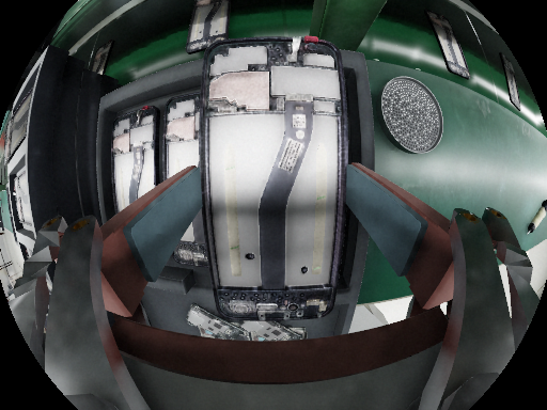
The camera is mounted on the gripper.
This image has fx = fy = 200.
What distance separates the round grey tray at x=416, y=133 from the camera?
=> 213 millimetres
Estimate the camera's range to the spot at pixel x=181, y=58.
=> 243 millimetres
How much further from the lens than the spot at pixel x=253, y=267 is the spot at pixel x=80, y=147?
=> 52 millimetres
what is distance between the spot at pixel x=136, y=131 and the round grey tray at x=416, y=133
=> 353 millimetres
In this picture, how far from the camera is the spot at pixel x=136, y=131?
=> 161 millimetres
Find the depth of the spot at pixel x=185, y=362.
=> 15 millimetres
